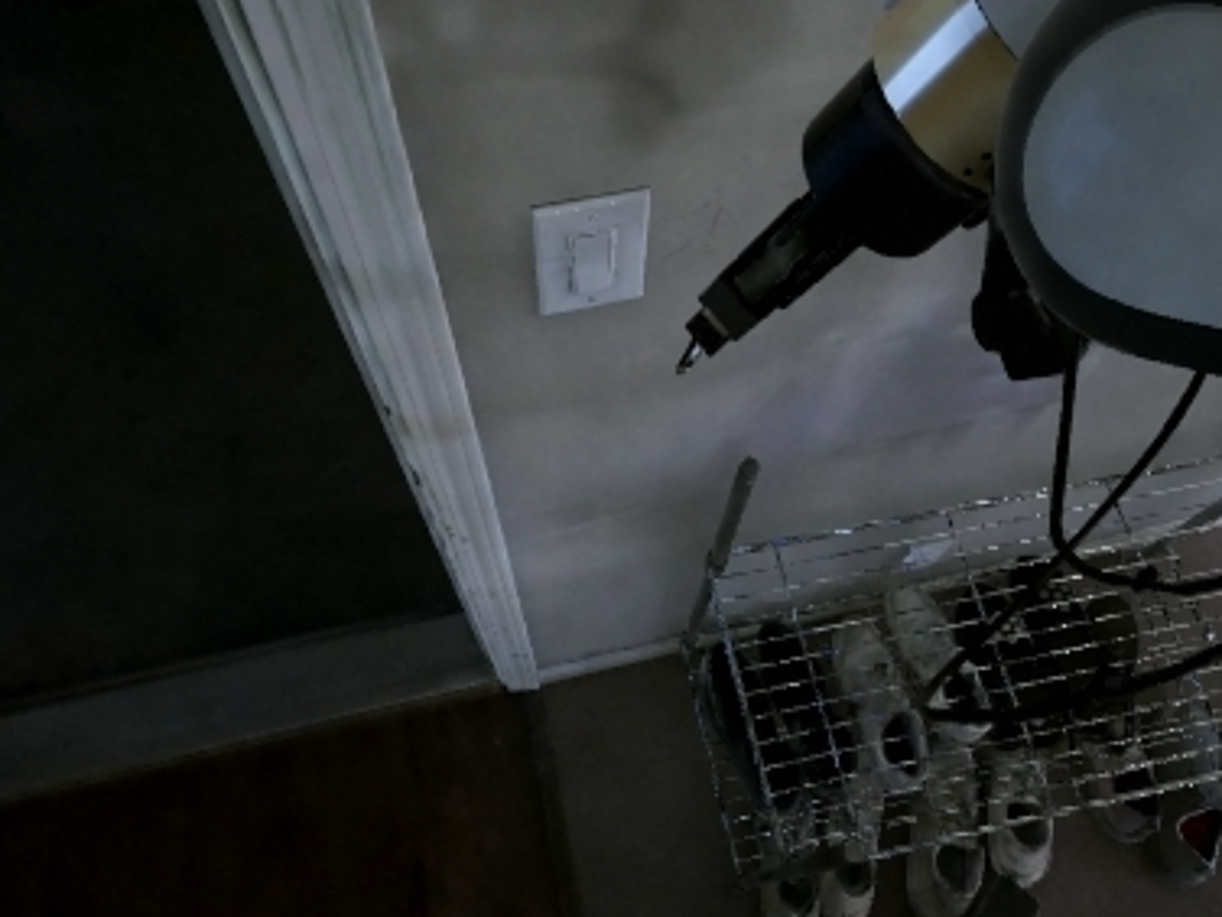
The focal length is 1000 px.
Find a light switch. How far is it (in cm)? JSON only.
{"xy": [632, 242], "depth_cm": 68.6}
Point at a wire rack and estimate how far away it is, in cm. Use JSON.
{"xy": [732, 508], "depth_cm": 111.8}
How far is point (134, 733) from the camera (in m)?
1.713
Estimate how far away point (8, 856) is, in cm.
165.1
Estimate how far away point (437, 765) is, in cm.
174.5
